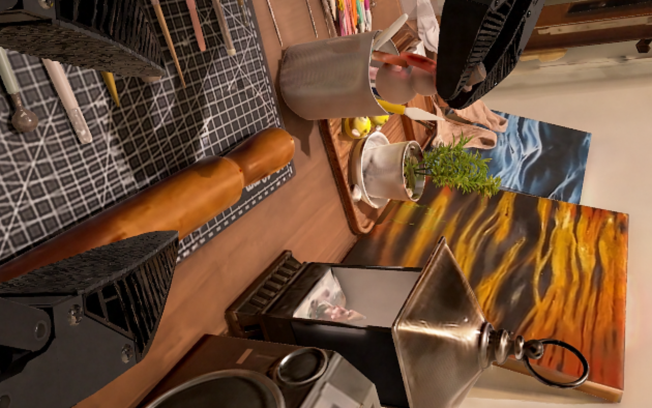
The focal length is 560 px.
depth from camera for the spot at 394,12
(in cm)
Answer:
About 77.9 cm from the camera.
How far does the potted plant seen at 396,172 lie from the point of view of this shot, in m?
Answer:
Somewhere near 0.627 m.
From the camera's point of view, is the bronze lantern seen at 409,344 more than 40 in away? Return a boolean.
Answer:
false
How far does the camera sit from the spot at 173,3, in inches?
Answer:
It's 16.5 in away.
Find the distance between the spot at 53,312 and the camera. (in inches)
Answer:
The depth is 4.8 in.
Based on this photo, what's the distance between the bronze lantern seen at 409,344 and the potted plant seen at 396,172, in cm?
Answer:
roughly 27.6 cm
